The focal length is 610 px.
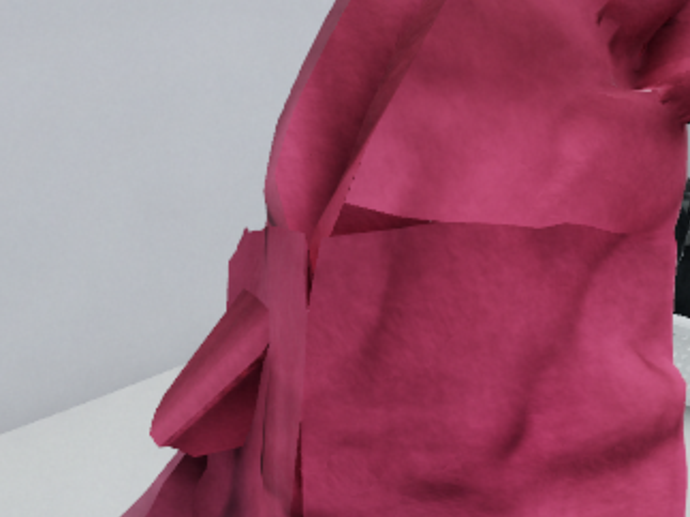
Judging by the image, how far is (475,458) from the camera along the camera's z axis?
3.33 inches

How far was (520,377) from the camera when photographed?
0.083 m

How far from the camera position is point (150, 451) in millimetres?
485

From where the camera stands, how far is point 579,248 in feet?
0.264

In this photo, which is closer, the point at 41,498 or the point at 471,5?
the point at 471,5

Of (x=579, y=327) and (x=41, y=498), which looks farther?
(x=41, y=498)

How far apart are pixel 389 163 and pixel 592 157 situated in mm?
31

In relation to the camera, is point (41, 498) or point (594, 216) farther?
point (41, 498)

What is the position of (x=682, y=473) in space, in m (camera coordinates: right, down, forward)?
(0.049, 0.034, 0.077)

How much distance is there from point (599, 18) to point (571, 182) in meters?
0.032

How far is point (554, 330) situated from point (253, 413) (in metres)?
0.060

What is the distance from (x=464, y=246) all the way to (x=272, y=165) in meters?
0.033

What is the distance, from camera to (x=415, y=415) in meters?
0.086

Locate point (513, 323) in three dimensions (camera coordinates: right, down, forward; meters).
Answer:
(0.023, 0.009, 0.082)

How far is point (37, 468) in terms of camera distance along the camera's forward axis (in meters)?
0.452

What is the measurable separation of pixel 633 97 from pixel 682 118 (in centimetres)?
1.1

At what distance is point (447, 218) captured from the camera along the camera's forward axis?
7.9 centimetres

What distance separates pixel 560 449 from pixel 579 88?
5.5 centimetres

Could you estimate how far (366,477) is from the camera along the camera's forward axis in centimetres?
9.1

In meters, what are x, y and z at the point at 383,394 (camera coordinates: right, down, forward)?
(0.005, 0.019, 0.086)

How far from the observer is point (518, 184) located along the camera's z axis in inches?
3.22
